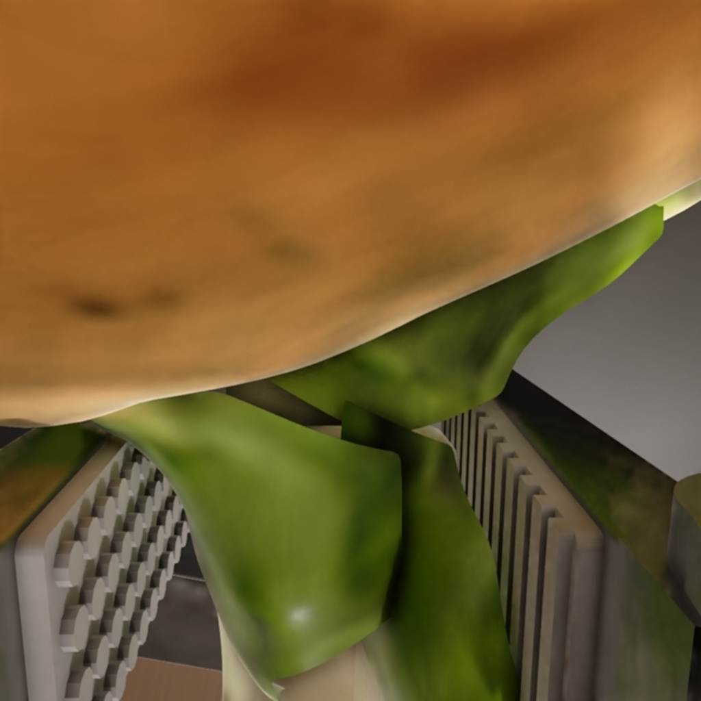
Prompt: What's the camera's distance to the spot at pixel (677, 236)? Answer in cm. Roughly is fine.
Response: 17 cm

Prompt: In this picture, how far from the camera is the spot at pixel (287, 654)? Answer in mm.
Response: 63 mm

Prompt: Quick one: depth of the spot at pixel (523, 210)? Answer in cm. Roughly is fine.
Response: 4 cm

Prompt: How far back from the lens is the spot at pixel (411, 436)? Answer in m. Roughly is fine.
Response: 0.07 m

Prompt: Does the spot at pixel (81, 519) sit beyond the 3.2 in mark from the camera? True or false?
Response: false

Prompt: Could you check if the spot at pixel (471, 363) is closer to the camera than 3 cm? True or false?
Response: false

